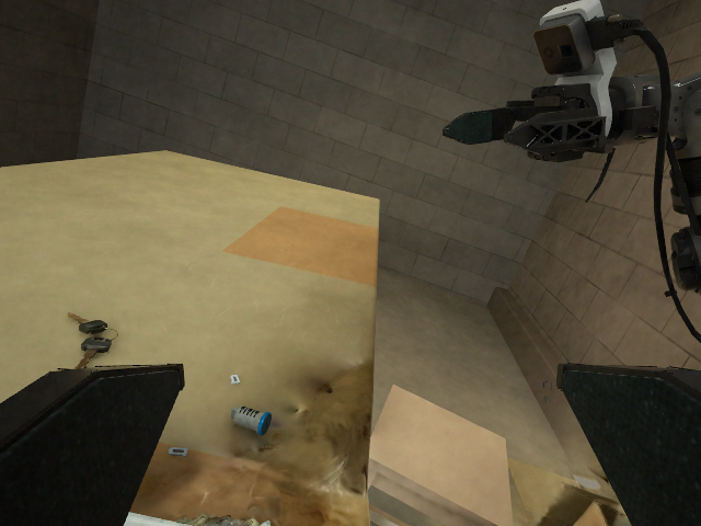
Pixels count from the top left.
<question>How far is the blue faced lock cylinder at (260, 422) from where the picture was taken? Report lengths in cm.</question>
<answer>About 30.4 cm</answer>
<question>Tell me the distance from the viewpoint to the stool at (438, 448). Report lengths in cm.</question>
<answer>About 88.7 cm</answer>
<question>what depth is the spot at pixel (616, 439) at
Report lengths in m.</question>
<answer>About 0.073 m</answer>
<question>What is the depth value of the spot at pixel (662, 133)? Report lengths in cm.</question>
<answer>About 34.2 cm</answer>
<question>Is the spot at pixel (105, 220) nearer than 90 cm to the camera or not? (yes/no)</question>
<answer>Yes</answer>
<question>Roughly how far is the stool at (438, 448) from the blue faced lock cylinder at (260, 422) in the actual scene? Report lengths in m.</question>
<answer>About 0.691 m</answer>
